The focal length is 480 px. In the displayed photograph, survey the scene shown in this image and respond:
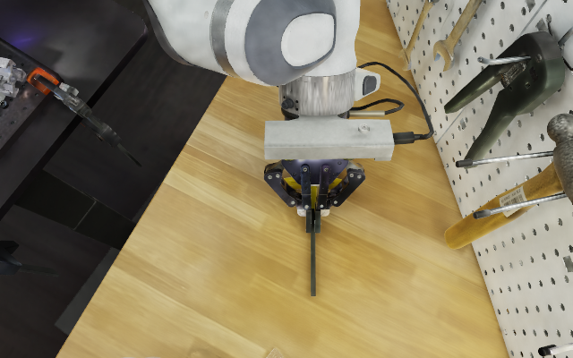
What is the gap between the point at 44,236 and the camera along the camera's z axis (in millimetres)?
1447

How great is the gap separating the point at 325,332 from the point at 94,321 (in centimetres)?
30.9

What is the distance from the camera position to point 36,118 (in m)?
0.692

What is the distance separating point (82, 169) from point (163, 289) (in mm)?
982

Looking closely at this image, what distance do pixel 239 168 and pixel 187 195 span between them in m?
0.084

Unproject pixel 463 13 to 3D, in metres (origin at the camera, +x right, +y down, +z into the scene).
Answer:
(0.185, -0.173, 0.507)

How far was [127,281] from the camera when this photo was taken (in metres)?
0.663

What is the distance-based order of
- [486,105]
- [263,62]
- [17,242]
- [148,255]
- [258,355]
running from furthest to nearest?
[17,242] → [148,255] → [258,355] → [486,105] → [263,62]

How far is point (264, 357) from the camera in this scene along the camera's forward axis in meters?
0.628

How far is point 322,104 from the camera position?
1.725ft

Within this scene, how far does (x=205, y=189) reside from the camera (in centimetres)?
69.7

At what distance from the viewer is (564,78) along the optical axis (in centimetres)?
38.3

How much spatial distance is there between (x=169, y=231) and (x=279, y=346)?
0.717ft

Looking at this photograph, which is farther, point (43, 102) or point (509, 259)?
point (43, 102)

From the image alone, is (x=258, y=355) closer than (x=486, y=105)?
No

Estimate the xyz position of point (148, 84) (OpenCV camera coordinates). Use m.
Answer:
(-0.452, -0.308, 1.582)

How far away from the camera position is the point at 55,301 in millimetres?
1390
